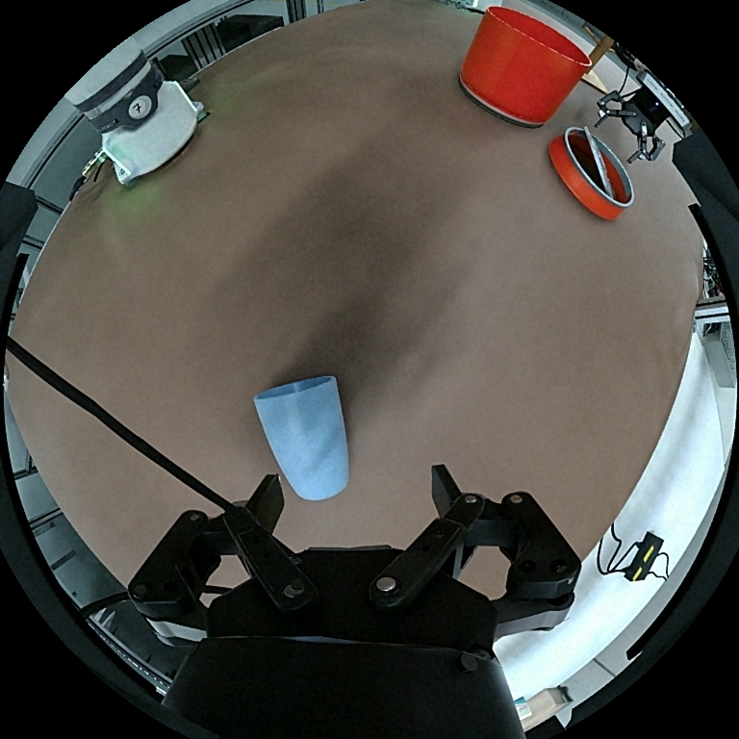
Of the two, the point at (516, 441) and the blue cup located at (322, 448), which one is farther back?
=> The point at (516, 441).
Estimate how far the point at (516, 441) lies from the point at (528, 178) in the physical scene.
=> 37.6 centimeters.
How far is the point at (533, 191) from me, looking through this camera?
=> 30.6 centimeters.
